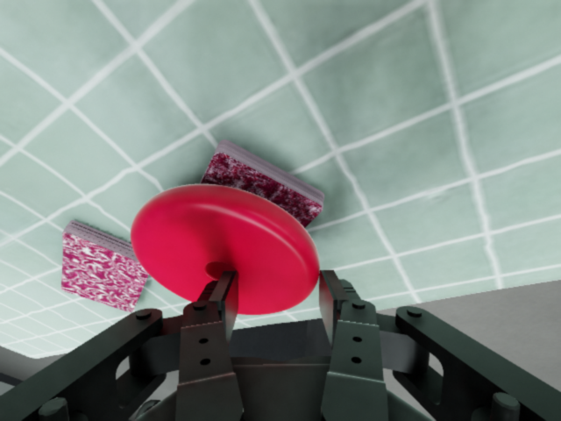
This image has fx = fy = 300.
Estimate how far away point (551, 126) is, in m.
0.113
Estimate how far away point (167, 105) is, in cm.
12.8
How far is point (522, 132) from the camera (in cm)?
11.7
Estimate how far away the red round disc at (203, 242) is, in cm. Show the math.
Real size ~ 9.1 cm
Edge pixels: (131, 224), (319, 271)
Apparent size = sqrt((319 - 131)**2 + (271 - 224)**2) = 194 px
Depth = focal length * real size / apparent size = 300 * 9.1 / 194 = 14.1 cm
